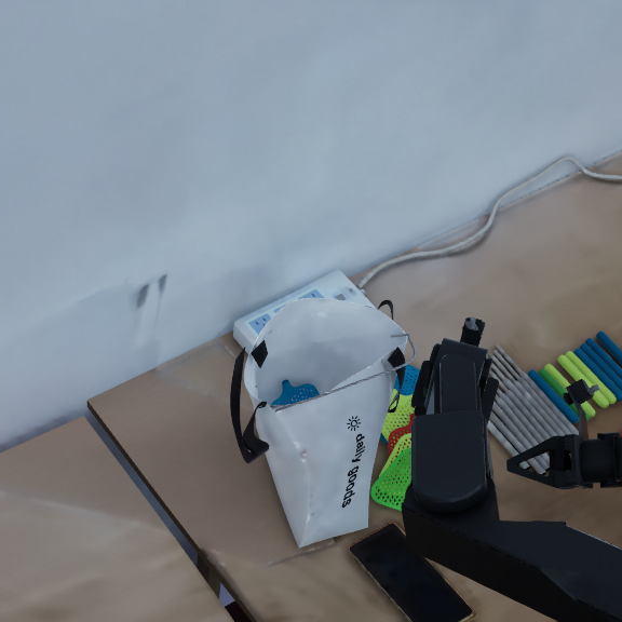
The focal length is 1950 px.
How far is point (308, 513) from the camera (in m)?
2.49
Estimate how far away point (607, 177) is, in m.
3.02
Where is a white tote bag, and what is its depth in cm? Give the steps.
Location: (338, 443)
Endpoints: (283, 508), (341, 300)
Size in pixels = √((341 - 283)² + (508 - 300)²) = 216 px
Real size ≈ 29.0 cm
Depth = focal length · real size / size in pixels = 1950 · 29.0 / 216 = 261.8 cm
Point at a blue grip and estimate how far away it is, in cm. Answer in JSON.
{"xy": [581, 353], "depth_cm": 277.0}
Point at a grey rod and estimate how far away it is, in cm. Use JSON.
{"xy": [550, 431], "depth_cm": 268.0}
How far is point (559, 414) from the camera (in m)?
2.70
